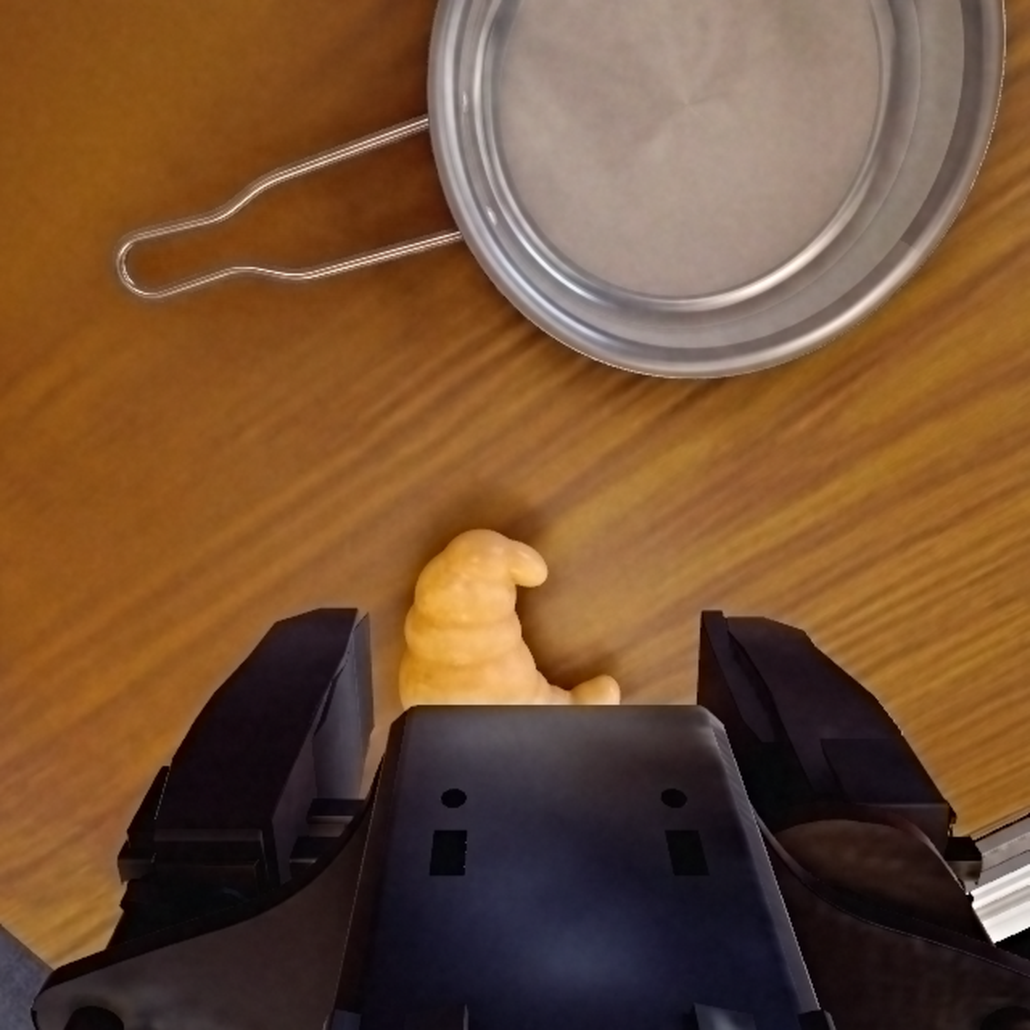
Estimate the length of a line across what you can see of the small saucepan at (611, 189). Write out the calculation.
True size ≈ 13.2 cm
Endpoints: (241, 189), (970, 189)
Size in the image = 970 - 241 = 729 px
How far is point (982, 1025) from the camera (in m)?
0.090
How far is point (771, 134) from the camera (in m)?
0.190
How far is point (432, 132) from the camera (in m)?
0.164
